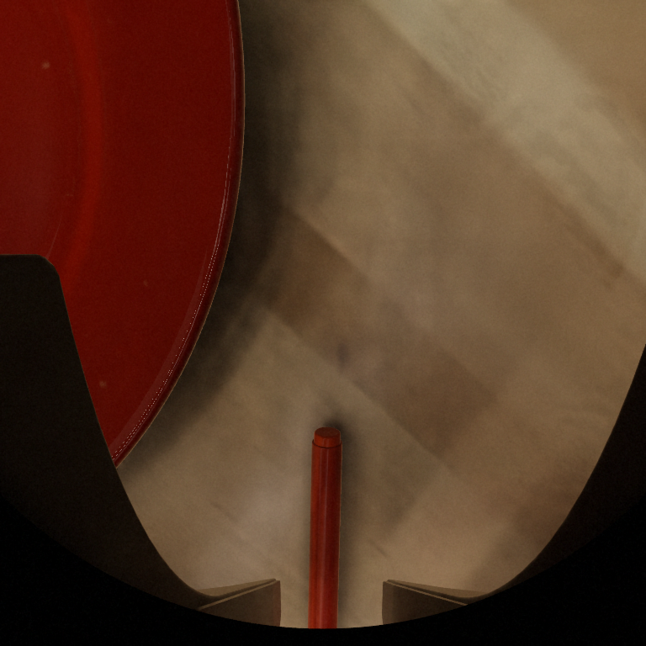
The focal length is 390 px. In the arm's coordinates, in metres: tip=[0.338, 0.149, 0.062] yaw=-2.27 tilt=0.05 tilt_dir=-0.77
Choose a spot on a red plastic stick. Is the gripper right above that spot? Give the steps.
Red plastic stick: pixel (318, 585)
Going straight down, the gripper lands at: (330, 572)
Offset right in the image ~ -0.004 m
Offset up in the image ~ -0.003 m
Image right, in the arm's axes = (cos(yaw), sin(yaw)) = (cos(-2.27), sin(-2.27)) = (-0.644, -0.765)
Image up, in the arm's axes = (-sin(yaw), cos(yaw)) = (0.765, -0.644)
Move = offset right * image right + offset up * image up = -0.004 * (-0.644, -0.765) + (-0.003) * (0.765, -0.644) = (0.000, 0.005) m
Goal = tip + move = (0.338, 0.149) + (0.000, 0.005) = (0.338, 0.154) m
Distance to move = sqrt(0.000**2 + 0.005**2) = 0.005 m
Lined up (within 0.02 m)? 0.005 < 0.02, so yes
